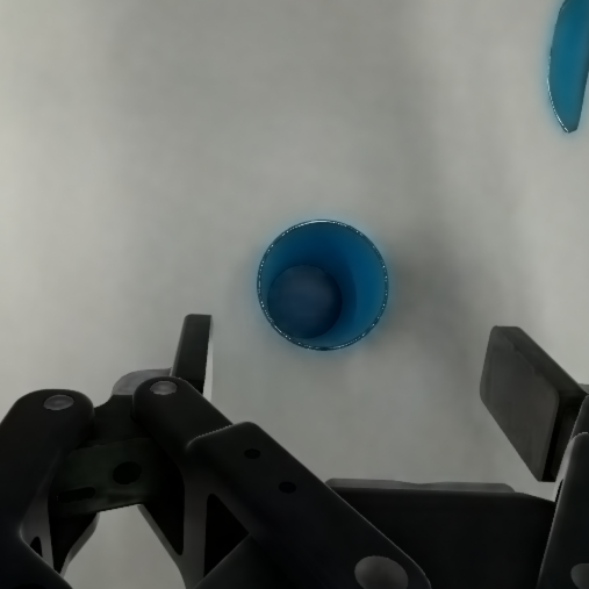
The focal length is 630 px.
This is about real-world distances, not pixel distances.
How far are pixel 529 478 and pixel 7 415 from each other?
207mm

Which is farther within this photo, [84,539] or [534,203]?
[534,203]

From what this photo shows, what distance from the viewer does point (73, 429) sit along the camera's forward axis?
103mm

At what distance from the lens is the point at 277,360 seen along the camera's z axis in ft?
0.80

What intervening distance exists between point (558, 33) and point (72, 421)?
25.4cm

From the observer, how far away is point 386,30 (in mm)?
265

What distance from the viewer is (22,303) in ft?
0.78

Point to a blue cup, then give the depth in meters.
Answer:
(299, 294), 0.245 meters

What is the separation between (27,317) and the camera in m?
0.24

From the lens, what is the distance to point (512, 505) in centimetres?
9.6

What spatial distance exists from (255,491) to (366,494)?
0.80 inches

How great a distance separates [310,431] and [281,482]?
0.16 m

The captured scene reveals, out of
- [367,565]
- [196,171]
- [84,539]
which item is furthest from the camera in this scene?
[196,171]

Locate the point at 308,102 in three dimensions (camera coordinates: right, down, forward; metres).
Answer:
(0.005, -0.078, 0.258)

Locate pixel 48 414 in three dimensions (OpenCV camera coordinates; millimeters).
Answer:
(-43, 21, 104)

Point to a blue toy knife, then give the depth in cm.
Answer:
(579, 51), 26.9 cm

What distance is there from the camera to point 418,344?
25.1cm

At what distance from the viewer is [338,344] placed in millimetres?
195

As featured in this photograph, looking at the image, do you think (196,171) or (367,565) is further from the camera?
(196,171)
